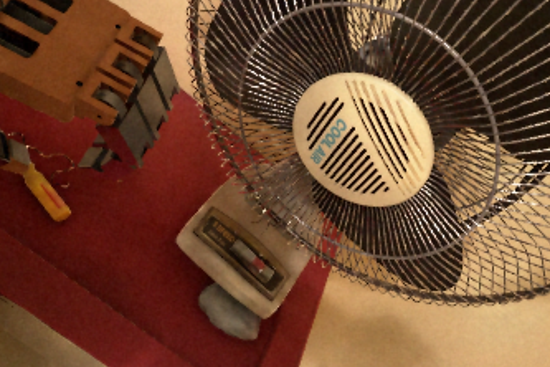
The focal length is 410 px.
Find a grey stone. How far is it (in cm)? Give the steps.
Pixel: (227, 319)
Edges: (201, 293), (257, 337)
Size in the image = √((257 − 201)² + (337 − 293)²) = 71 px
Physical size ≈ 9.3 cm
Distance = focal length × physical size ÷ size in the image = 410 × 9.3 ÷ 71 = 53.7 cm
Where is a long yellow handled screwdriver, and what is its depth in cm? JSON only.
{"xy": [52, 202], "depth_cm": 47.3}
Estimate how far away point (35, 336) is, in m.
0.42
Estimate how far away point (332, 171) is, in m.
0.36
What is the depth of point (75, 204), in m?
0.51
